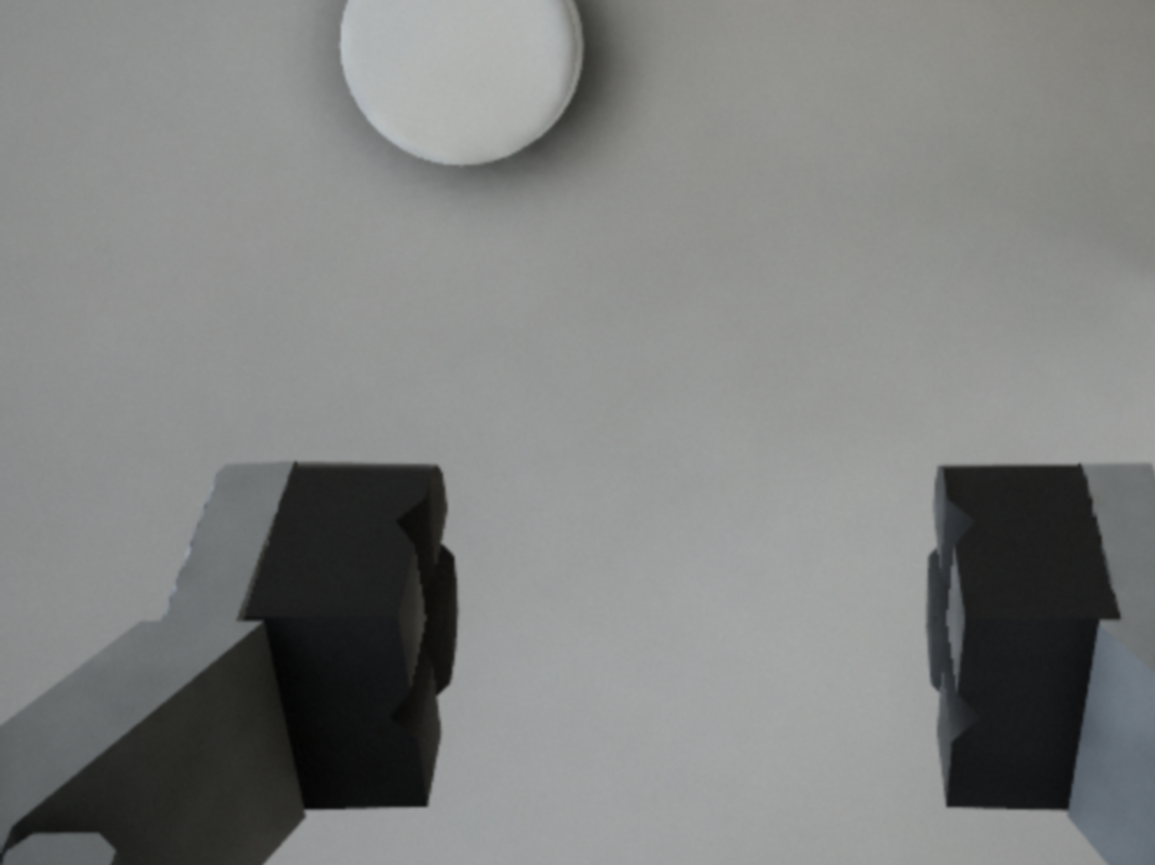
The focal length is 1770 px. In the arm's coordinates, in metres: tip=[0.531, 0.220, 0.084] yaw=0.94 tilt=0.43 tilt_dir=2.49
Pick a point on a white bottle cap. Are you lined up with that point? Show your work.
White bottle cap: pixel (458, 73)
Going straight down, the gripper lands at: (707, 281)
Gap right in the image ≈ -0.030 m
Gap up in the image ≈ 0.028 m
Image right, in the arm's axes = (cos(yaw), sin(yaw)) = (cos(0.94), sin(0.94)) = (0.590, 0.808)
Image up, in the arm's axes = (-sin(yaw), cos(yaw)) = (-0.808, 0.590)
Move = gap right * image right + gap up * image up = -0.030 * (0.590, 0.808) + 0.028 * (-0.808, 0.590) = (-0.040, -0.008) m
Goal = tip + move = (0.531, 0.220) + (-0.040, -0.008) = (0.491, 0.212) m
Length of the move = sqrt((-0.040)^2 + (-0.008)^2) = 0.041 m
Lined up (within 0.02 m)? 0.041 >= 0.02, so no
